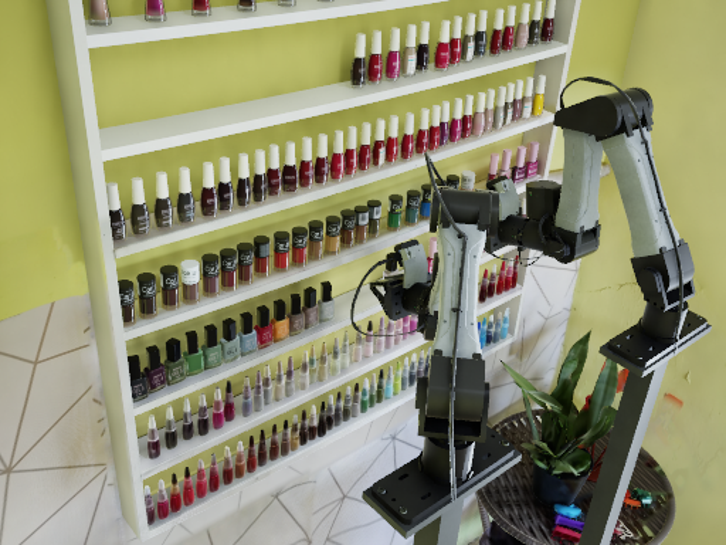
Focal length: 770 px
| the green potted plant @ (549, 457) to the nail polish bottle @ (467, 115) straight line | 0.89 m |
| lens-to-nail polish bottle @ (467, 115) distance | 1.46 m |
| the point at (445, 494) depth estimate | 0.94 m |
